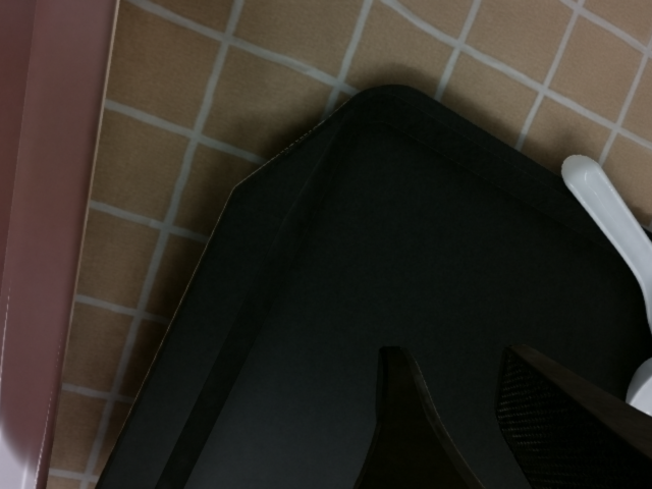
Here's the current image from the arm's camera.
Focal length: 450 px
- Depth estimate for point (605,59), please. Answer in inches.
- 8.6 inches
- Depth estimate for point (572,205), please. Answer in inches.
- 8.4 inches
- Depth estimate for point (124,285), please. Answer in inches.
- 7.1 inches
